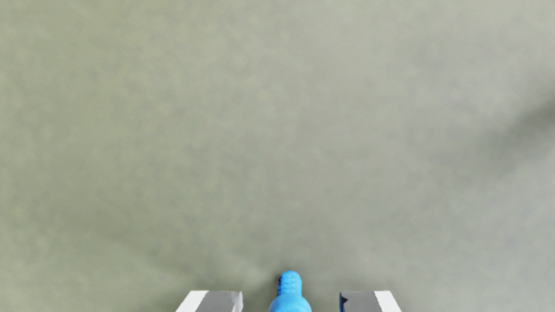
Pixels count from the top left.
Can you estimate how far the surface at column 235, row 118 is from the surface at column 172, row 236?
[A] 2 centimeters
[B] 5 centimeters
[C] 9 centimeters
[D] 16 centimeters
[B] 5 centimeters

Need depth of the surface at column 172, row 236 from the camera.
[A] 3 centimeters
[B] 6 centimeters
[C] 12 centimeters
[C] 12 centimeters

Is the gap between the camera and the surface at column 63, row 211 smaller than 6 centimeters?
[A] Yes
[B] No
[B] No

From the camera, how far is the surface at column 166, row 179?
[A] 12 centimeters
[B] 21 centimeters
[A] 12 centimeters

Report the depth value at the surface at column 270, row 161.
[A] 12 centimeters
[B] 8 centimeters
[A] 12 centimeters

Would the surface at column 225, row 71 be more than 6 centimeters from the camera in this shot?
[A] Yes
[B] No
[A] Yes

